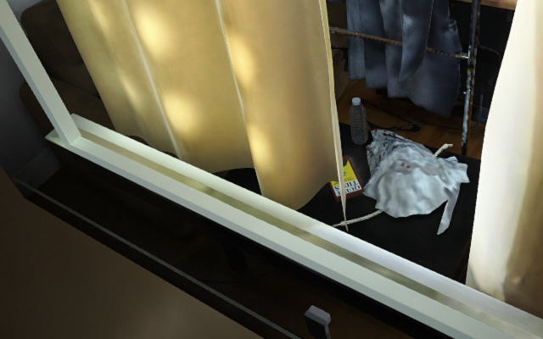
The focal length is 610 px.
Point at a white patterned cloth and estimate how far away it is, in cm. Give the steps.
Pixel: (400, 182)
Opposite edges: (369, 165), (456, 199)
Apparent span = sqrt((456 - 369)^2 + (199 - 165)^2) = 93 px
Real span: about 33.5 cm
Distance from the camera = focal length * real span / apparent span = 610 * 33.5 / 93 = 219.7 cm
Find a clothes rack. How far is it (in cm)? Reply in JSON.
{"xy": [464, 151], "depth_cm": 215.0}
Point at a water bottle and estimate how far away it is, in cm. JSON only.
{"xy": [360, 137], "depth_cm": 223.9}
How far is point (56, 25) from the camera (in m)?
2.538
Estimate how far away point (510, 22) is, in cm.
299.1
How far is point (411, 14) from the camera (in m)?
1.683
